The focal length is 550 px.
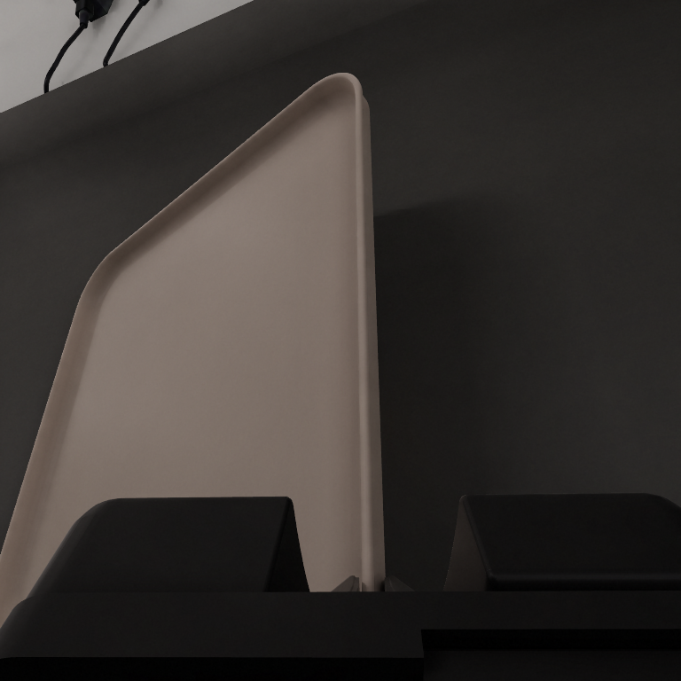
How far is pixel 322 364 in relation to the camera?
0.678ft

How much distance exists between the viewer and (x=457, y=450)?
25.1 centimetres

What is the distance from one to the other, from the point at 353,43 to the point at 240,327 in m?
0.309

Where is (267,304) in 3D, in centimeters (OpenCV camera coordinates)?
(-3.3, -1.6, 24.9)

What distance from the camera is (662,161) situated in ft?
0.925

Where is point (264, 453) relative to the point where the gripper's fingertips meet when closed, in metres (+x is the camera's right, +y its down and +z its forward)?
(-0.037, -0.026, 0.056)

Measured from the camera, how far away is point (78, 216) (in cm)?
48.4

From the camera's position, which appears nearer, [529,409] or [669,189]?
[529,409]

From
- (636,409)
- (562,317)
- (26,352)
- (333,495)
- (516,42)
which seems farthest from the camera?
(26,352)

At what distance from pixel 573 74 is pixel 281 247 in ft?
0.724

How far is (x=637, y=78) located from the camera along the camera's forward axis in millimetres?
315

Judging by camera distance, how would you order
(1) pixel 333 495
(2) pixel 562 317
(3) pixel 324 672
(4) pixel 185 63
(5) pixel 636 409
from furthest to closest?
(4) pixel 185 63
(2) pixel 562 317
(5) pixel 636 409
(1) pixel 333 495
(3) pixel 324 672

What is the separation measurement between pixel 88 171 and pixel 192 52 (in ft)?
0.525

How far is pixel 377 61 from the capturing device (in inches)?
16.63

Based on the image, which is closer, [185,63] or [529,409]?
[529,409]

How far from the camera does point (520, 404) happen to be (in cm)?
25.0

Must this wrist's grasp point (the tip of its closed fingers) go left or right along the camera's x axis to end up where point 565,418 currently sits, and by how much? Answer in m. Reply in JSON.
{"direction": "right", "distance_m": 0.089}

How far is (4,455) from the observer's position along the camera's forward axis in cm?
37.0

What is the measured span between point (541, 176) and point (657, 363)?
12.6 cm

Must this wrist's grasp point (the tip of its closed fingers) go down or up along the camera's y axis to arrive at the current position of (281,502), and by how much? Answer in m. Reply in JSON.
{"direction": "up", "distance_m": 0.054}

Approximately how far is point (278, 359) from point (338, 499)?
7.1 centimetres

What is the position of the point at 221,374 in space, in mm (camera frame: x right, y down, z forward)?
(-55, 16, 252)

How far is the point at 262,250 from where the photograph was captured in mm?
272

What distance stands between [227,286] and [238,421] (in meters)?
0.082

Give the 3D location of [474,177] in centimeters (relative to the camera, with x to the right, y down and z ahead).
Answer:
(8.0, -9.6, 32.6)

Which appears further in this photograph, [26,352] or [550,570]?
[26,352]

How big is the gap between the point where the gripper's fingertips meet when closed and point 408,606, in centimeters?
12.4
